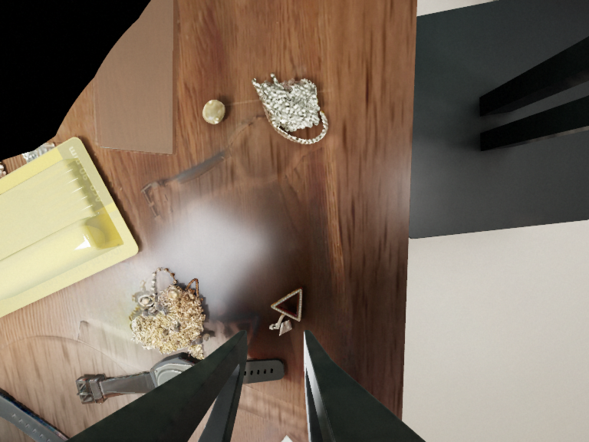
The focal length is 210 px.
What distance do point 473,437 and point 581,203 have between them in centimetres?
110.7

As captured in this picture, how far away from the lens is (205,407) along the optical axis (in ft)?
0.199

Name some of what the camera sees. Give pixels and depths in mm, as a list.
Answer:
- triangle earring (287, 324): 147 mm
- gold trinket (213, 117): 128 mm
- silver chain (284, 100): 126 mm

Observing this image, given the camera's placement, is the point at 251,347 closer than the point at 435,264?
Yes

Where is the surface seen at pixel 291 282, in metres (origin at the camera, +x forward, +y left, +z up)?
(0.147, 0.002, -0.042)

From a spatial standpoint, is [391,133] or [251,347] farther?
[251,347]

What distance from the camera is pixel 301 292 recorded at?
0.473 ft

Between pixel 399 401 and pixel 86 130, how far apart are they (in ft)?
0.940

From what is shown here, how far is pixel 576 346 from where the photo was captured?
2.932ft

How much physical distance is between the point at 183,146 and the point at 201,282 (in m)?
0.094

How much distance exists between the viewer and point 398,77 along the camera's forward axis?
12.5 cm

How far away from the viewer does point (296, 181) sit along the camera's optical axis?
138 millimetres

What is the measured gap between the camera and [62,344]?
16.9 cm

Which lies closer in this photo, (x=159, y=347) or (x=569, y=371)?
(x=159, y=347)

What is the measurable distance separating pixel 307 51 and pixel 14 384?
34.0cm

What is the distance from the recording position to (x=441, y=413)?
982 millimetres

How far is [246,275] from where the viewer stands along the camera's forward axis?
0.149 m

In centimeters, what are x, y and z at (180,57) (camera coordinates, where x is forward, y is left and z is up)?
(13.3, 7.0, 10.1)
